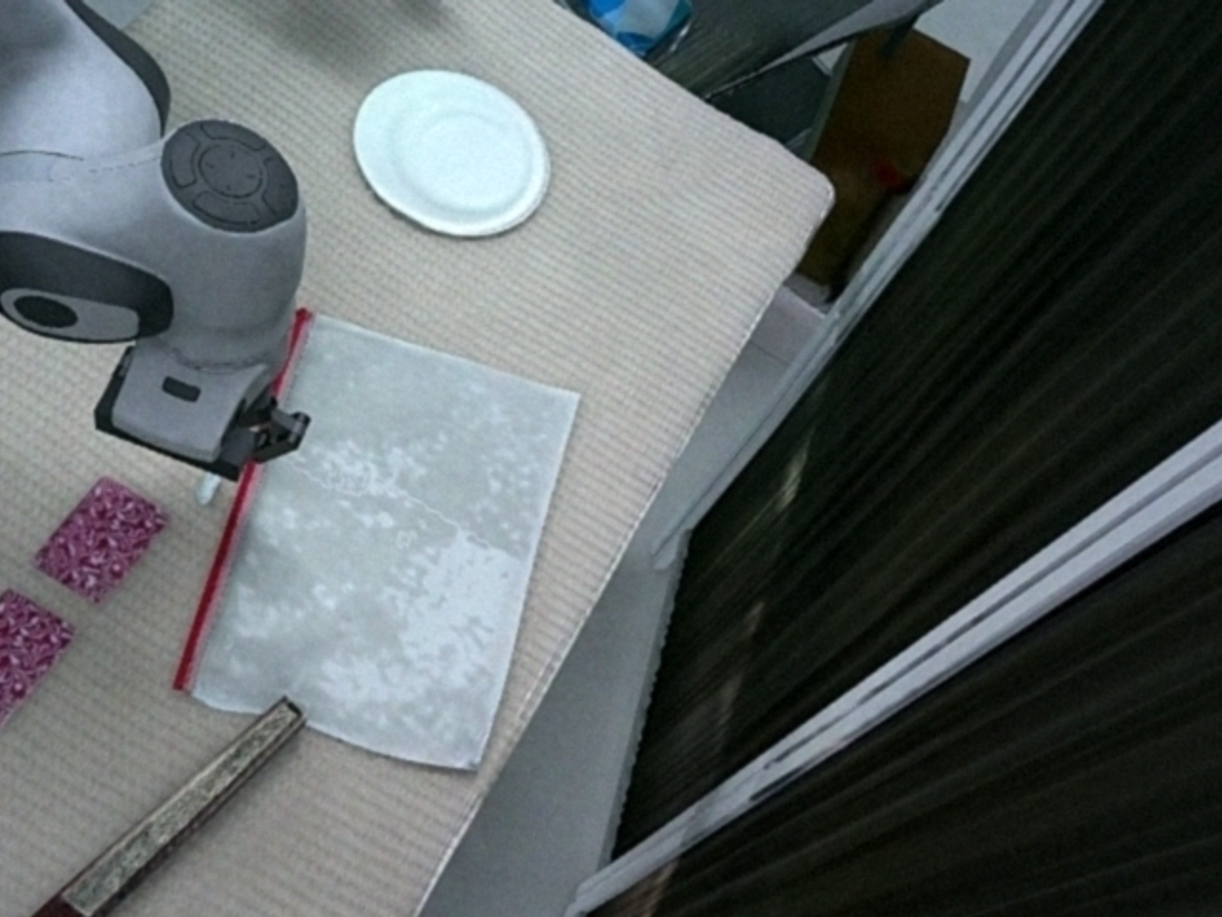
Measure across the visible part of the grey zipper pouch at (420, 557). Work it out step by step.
True span ≈ 23.0 cm
Endpoints: (234, 500), (526, 590)
Span in pixels = sqrt((526 - 234)^2 + (590 - 500)^2) = 306 px
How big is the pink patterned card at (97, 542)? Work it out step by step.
True span ≈ 8.4 cm
Endpoints: (64, 584), (137, 494)
Span in pixels = sqrt((137 - 64)^2 + (584 - 494)^2) = 116 px
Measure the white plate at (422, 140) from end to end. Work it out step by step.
True span ≈ 17.3 cm
Endpoints: (361, 107), (542, 198)
Span in pixels = sqrt((542 - 361)^2 + (198 - 107)^2) = 203 px
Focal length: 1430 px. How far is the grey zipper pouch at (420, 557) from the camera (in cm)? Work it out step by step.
Distance = focal length * true span / span in pixels = 1430 * 23.0 / 306 = 107.5 cm
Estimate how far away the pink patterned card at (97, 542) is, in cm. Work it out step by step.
Distance = focal length * true span / span in pixels = 1430 * 8.4 / 116 = 103.6 cm
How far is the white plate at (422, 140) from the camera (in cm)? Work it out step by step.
Distance = focal length * true span / span in pixels = 1430 * 17.3 / 203 = 121.9 cm
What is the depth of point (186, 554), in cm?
105.5
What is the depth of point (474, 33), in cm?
132.6
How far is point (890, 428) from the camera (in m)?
1.237
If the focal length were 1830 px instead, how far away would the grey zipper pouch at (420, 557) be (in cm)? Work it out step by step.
Distance = focal length * true span / span in pixels = 1830 * 23.0 / 306 = 137.5 cm
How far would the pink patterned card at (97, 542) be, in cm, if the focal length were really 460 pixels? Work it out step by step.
Distance = focal length * true span / span in pixels = 460 * 8.4 / 116 = 33.3 cm
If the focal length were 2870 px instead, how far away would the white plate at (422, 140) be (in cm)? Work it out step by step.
Distance = focal length * true span / span in pixels = 2870 * 17.3 / 203 = 244.6 cm
